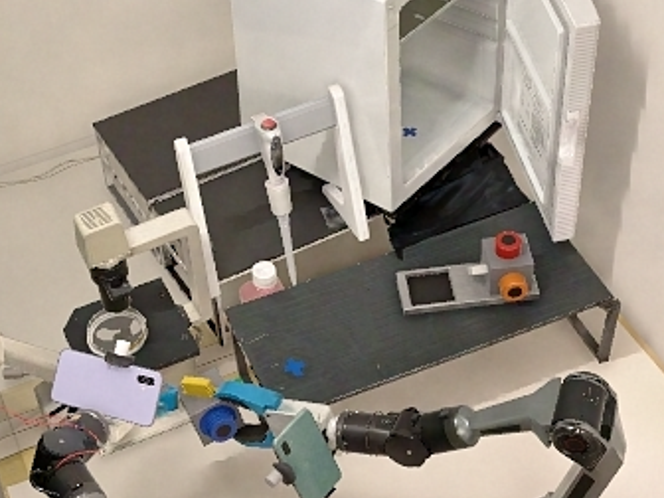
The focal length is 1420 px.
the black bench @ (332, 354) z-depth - 2.25 meters
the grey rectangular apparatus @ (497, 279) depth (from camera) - 2.28 meters
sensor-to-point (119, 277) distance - 2.14 meters
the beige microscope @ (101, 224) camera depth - 2.07 meters
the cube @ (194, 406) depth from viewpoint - 2.07 meters
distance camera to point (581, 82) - 2.10 meters
